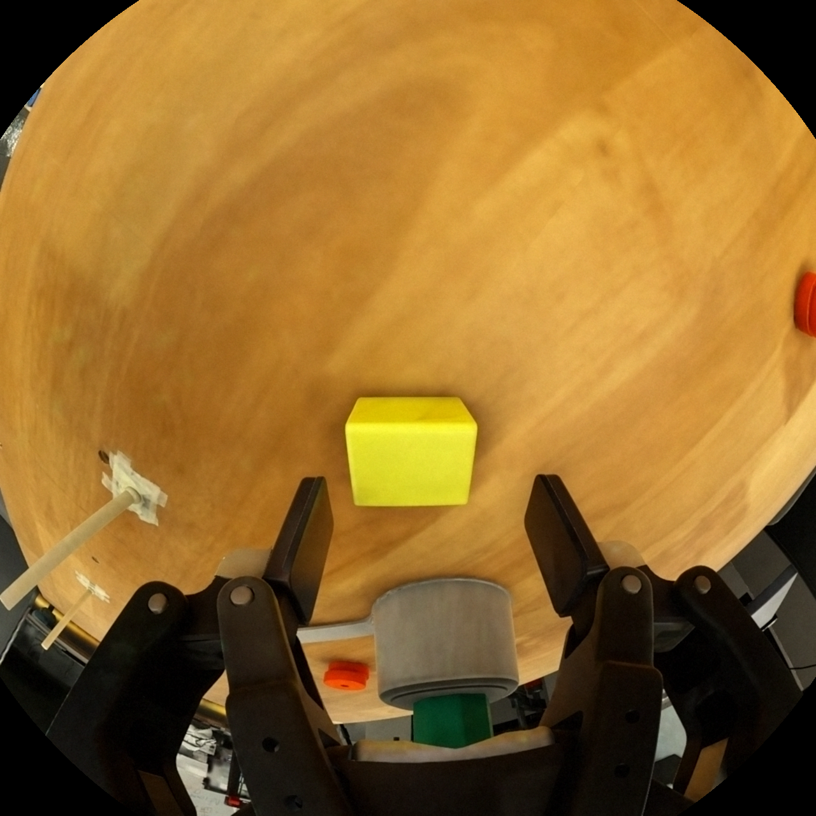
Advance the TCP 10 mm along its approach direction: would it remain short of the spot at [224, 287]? yes
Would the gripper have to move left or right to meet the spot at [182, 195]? left
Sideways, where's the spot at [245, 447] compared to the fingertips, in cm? left: 7.1
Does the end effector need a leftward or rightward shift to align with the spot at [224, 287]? left
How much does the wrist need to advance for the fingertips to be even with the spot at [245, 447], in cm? 2.2
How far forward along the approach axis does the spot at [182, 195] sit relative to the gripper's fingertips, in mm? 19
